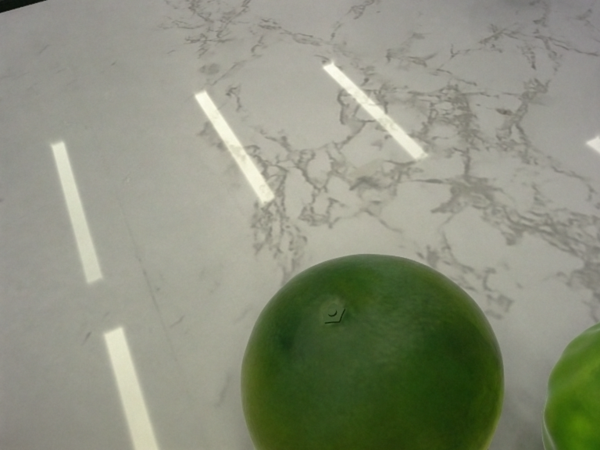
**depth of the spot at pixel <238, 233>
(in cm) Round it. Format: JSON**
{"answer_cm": 24}

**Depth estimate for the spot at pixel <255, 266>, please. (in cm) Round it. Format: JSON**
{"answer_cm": 22}

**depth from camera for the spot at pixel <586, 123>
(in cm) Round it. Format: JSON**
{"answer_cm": 26}

